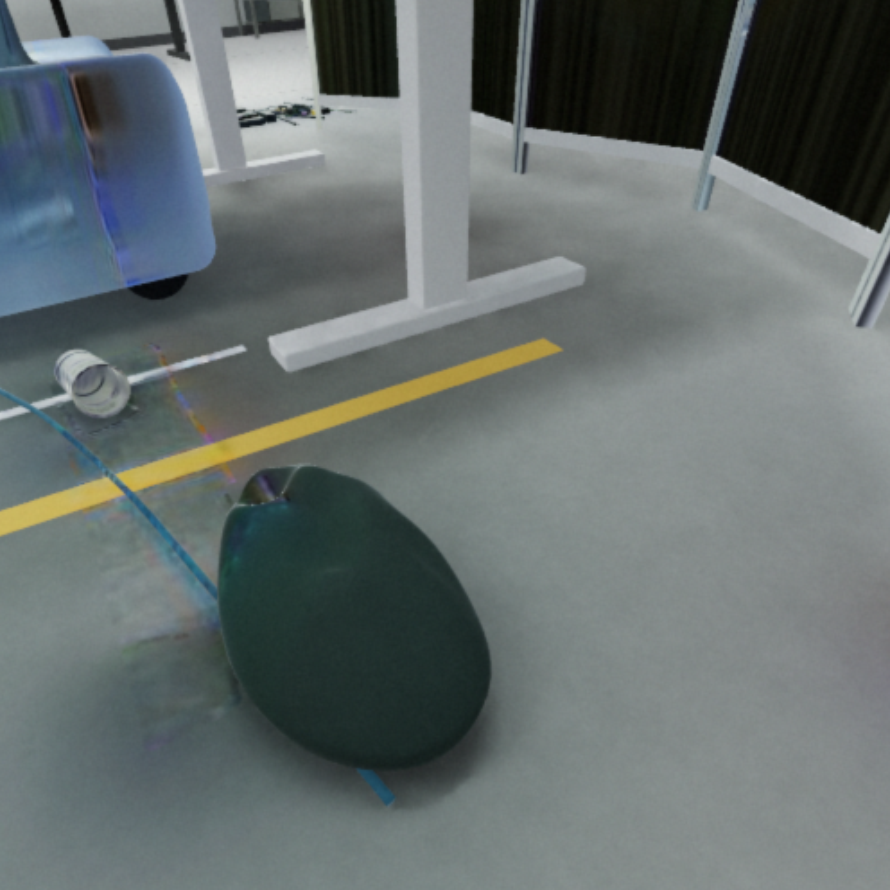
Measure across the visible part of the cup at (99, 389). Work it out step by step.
True size ~ 10.3 cm
Edges: (55, 366), (125, 403)
Apparent size = sqrt((125 - 55)**2 + (403 - 366)**2) = 79 px
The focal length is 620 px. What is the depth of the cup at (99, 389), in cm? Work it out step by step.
Depth = focal length * true size / apparent size = 620 * 10.3 / 79 = 80.8 cm
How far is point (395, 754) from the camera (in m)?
0.40
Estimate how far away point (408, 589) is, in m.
0.44
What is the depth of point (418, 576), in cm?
44.6
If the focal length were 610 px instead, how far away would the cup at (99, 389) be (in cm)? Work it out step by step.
Depth = focal length * true size / apparent size = 610 * 10.3 / 79 = 79.5 cm
